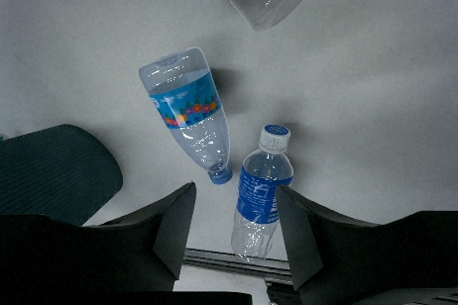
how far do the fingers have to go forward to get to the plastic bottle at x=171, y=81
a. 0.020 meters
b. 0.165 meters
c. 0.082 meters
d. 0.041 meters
c. 0.082 meters
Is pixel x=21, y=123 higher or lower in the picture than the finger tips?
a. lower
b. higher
b. higher
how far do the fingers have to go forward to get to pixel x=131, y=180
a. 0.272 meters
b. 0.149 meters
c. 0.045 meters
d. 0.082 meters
b. 0.149 meters
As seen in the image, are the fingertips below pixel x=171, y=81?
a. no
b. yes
b. yes
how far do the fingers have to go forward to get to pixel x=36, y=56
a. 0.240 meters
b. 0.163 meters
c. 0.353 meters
a. 0.240 meters
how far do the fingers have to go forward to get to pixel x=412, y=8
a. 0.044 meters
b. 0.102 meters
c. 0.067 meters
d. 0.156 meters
b. 0.102 meters
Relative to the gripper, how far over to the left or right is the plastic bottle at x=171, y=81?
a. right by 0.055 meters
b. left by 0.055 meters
b. left by 0.055 meters
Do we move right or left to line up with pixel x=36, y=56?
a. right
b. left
b. left
